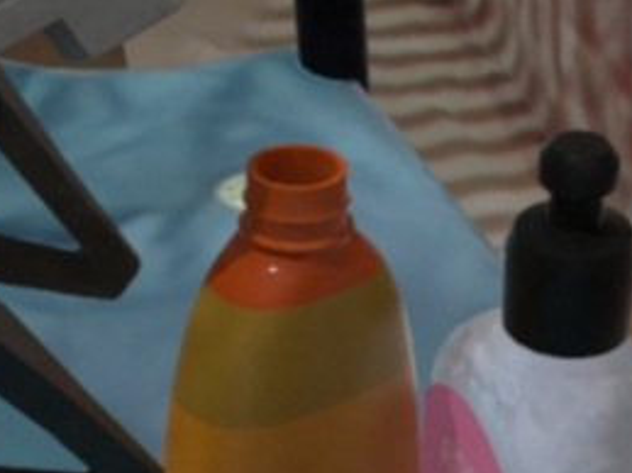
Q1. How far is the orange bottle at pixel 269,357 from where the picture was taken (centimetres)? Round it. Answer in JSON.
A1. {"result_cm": 51}

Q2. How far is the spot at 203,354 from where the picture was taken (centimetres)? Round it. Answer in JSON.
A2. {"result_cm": 52}

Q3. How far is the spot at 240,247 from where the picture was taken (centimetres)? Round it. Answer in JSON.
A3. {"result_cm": 52}

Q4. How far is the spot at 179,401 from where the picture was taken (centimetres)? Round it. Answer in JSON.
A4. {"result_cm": 52}

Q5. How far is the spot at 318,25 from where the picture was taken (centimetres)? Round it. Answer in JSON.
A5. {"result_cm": 102}

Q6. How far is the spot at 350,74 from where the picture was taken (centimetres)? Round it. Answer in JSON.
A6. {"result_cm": 104}

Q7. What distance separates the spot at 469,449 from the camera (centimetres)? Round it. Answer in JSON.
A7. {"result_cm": 56}

